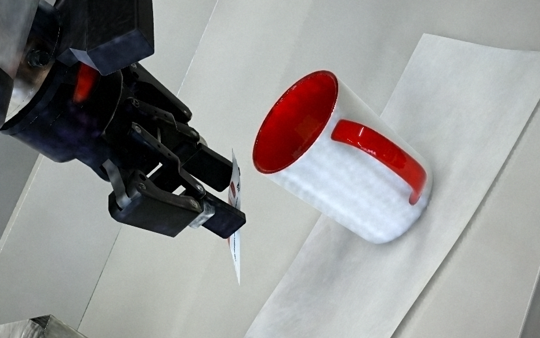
What is the depth value of the white mug at (359,185)? A rough figure will do. That's 1.4 m.
Measure the straight-line distance from the point at (213,228) to the point at (511,297). A rough figure will do. I'd say 0.2 m.
Say which is more distant from the camera: the point at (86,208) or the small white red packet at (234,180). The point at (86,208) is the farther one.
Distance of the point at (276,1) from the lens? A rough figure will do. It's 1.8 m away.
What's the depth to the point at (213,228)? A rough figure will do. It's 1.3 m away.
